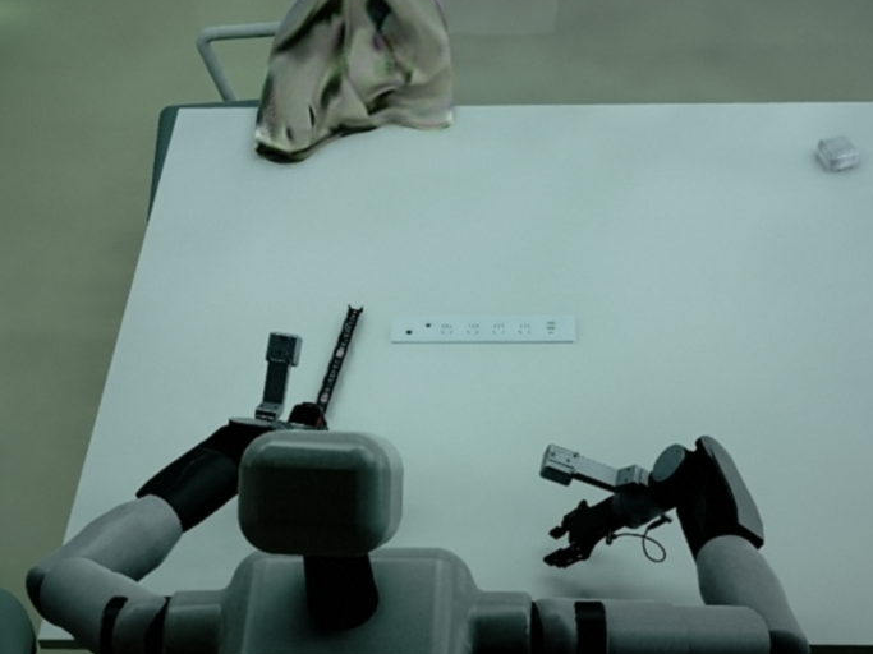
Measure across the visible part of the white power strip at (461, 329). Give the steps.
Physical size: about 29.8 cm
Edge pixels: (391, 329), (574, 329)
Size in the image = 574 - 391 = 183 px
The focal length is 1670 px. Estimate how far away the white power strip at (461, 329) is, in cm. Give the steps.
Distance from the camera = focal length * physical size / size in the image = 1670 * 29.8 / 183 = 271.9 cm
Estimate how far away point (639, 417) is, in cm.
256.1
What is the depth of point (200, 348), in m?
2.703
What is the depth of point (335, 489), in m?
1.574
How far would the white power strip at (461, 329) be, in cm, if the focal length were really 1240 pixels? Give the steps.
Distance from the camera = focal length * physical size / size in the image = 1240 * 29.8 / 183 = 201.9 cm
